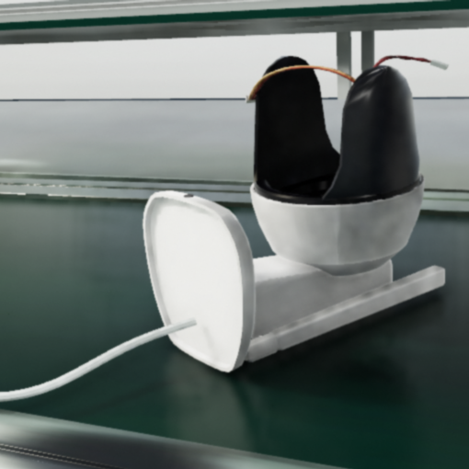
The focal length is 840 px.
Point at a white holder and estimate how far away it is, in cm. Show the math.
Pixel: (265, 296)
Opposite edges: (152, 286), (391, 262)
Size in the image = √((391 - 152)² + (286 - 262)²) = 240 px
Real size ≈ 12.4 cm
Depth = focal length · real size / size in the image = 840 · 12.4 / 240 = 43.4 cm
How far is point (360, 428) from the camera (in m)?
0.346
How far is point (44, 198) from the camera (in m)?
0.715
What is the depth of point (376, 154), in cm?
39.5
